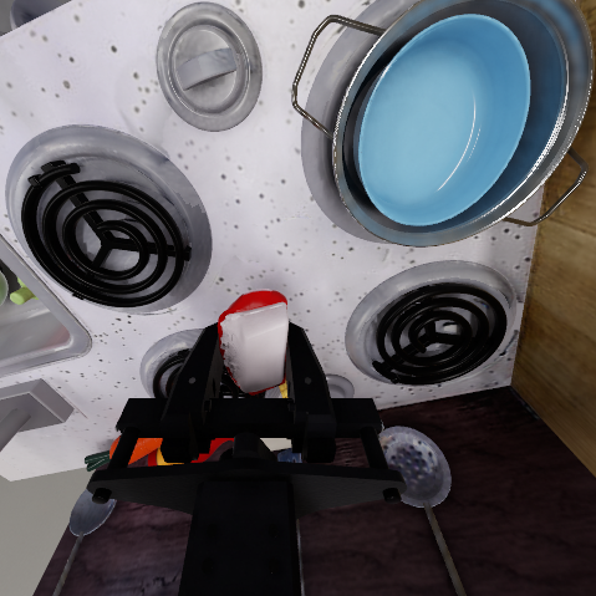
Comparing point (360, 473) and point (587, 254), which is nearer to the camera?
point (360, 473)

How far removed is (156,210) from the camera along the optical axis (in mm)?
139

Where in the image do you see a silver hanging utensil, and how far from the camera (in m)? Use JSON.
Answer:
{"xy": [97, 513], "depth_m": 0.289}

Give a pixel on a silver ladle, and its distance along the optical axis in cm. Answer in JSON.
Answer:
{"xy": [429, 463], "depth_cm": 26.1}

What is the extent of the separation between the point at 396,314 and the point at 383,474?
0.130 meters

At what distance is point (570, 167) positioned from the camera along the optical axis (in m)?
0.158

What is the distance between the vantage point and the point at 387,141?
0.422 feet

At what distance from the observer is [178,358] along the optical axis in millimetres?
218

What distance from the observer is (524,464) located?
0.841 ft

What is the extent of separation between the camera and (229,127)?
0.127m

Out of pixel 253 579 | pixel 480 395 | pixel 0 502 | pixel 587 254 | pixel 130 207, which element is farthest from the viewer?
pixel 0 502

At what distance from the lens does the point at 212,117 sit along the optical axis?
0.398 ft

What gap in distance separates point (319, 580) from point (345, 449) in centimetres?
8.9

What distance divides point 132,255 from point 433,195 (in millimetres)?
198

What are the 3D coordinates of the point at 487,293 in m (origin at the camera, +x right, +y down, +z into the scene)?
(0.131, -0.011, 0.208)

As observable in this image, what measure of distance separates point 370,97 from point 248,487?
5.75 inches

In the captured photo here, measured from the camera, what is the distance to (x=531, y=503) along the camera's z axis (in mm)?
240

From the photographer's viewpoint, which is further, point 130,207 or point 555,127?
point 130,207

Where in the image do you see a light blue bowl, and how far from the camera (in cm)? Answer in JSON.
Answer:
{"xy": [434, 135], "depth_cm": 13.0}

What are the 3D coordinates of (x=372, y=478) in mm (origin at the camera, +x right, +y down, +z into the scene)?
(21, 53, 96)
